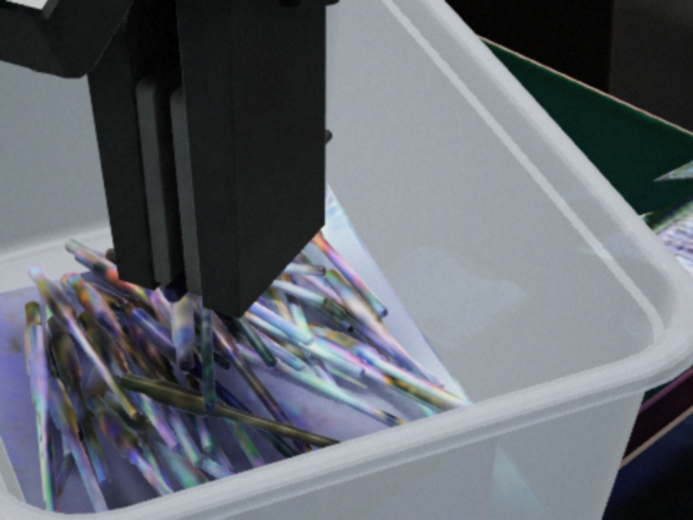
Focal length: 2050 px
What depth does the camera see point (208,358) at? Answer in a sentence.
Measured from the camera, point (208,358) is 37.9 cm away.

What's the distance from my viewpoint to point (624,512)? Answer in a sentence.
From the lens, point (624,512) is about 38.1 cm away.

How far apart, point to point, are point (624,512) and point (286,202)? Answer in a sentence.
As the crow flies, point (624,512) to point (286,202) is 10.4 cm.

Depth to point (199,348), please. Answer in a sentence.
In this image, the depth of point (199,348) is roughly 39.2 cm.

For this image, determine the depth of point (656,397). Answer in a sentence.
The depth at point (656,397) is 39.5 cm.

Give the depth of point (199,140) relative to the camera. Answer in a sentence.
Point (199,140) has a depth from the camera of 29.7 cm.

Seen from the camera, which is farther off, point (286,202) or point (276,383)? Answer in a sentence.
Comparing how far point (286,202) and point (276,383) are from the camera, the farther is point (276,383).

